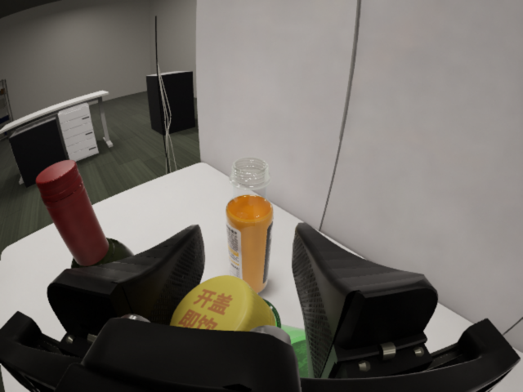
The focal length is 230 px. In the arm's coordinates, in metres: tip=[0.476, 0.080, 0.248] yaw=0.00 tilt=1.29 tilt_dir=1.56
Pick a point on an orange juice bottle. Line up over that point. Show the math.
Orange juice bottle: at (252, 257)
Where the gripper would land: (248, 362)
Offset right in the picture ≈ 0.001 m
Offset up in the picture ≈ 0.097 m
Picture right, in the arm's axes = (cos(yaw), sin(yaw)) = (cos(0.00), sin(0.00)) = (1.000, 0.000)
Picture up, in the arm's axes = (-sin(yaw), cos(yaw)) = (0.000, 1.000)
Move = offset right · picture right + offset up · picture up = 0.001 · (1.000, 0.000) + 0.097 · (0.000, 1.000) = (0.001, 0.097) m
New position = tip + move = (0.476, 0.080) + (0.001, 0.097) = (0.477, 0.177) m
Distance to move = √(0.001² + 0.097²) = 0.097 m
Lined up before moving (within 0.02 m)? 0.097 ≥ 0.02, so no
